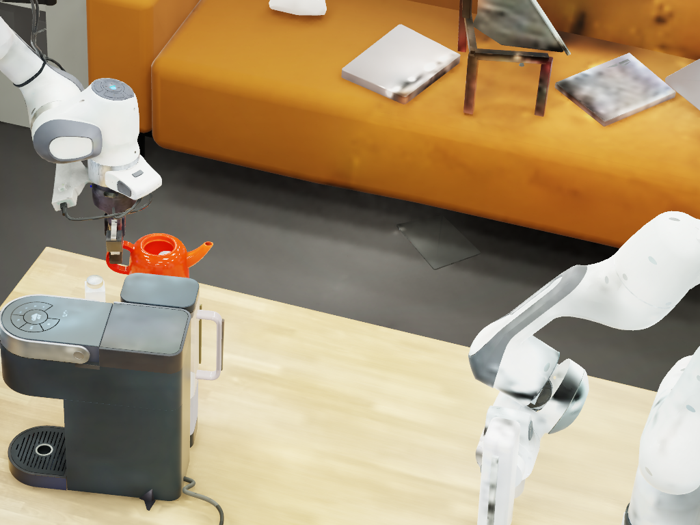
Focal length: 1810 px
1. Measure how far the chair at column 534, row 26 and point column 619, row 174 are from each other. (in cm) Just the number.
42
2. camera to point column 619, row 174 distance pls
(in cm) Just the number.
440
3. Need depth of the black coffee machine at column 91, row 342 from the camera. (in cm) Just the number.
275
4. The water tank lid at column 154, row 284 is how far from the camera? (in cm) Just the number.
288
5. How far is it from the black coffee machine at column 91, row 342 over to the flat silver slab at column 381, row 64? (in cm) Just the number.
203
